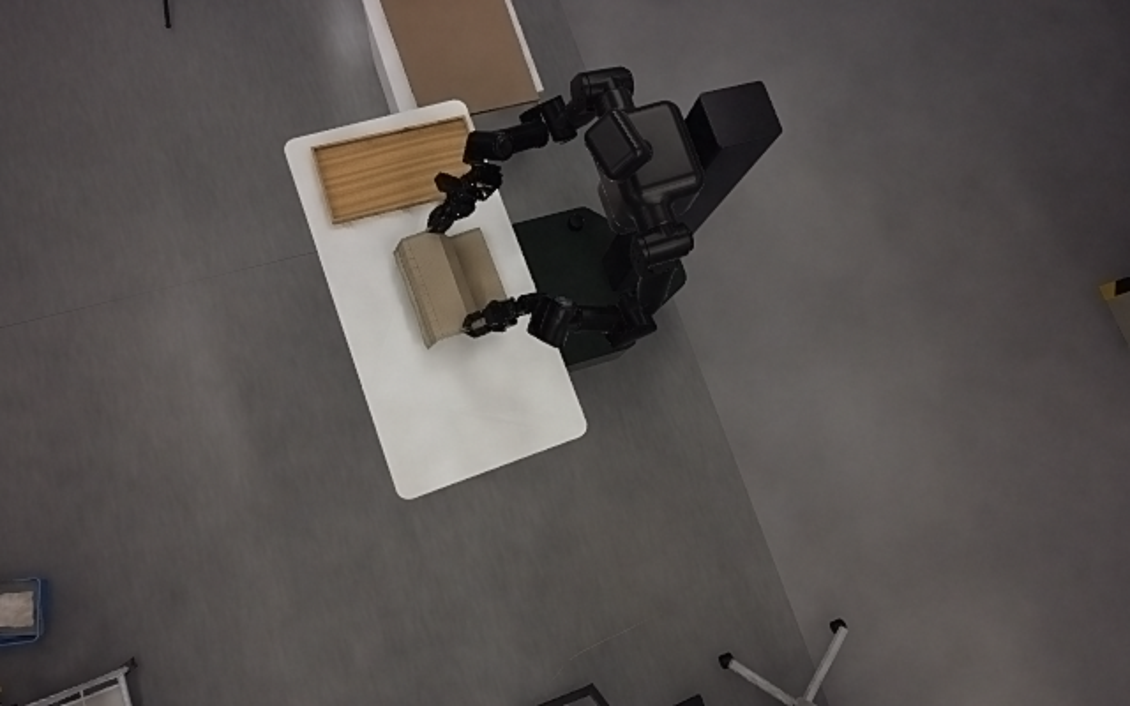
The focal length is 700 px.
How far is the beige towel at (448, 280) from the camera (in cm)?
217.6
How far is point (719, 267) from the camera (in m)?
3.21
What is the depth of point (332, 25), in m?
3.19
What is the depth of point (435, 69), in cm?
270.5
